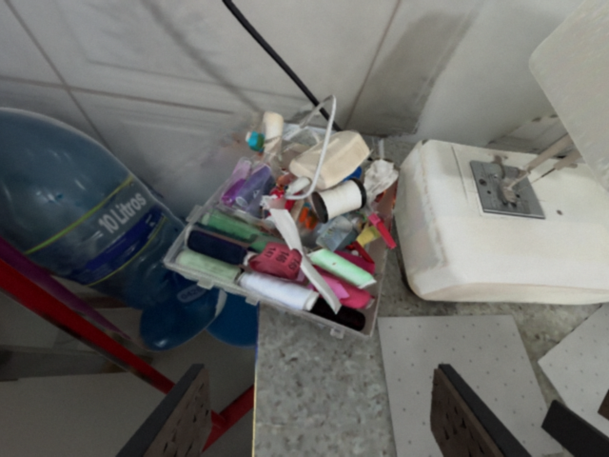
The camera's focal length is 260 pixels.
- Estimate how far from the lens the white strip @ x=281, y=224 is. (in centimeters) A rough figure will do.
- around 21 cm
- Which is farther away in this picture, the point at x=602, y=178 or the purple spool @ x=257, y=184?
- the purple spool @ x=257, y=184
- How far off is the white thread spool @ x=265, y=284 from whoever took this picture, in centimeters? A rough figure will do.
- around 20 cm
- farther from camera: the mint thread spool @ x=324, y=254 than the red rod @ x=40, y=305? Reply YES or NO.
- NO
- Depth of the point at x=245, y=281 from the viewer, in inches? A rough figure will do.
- around 8 in
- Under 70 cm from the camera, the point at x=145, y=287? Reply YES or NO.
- YES
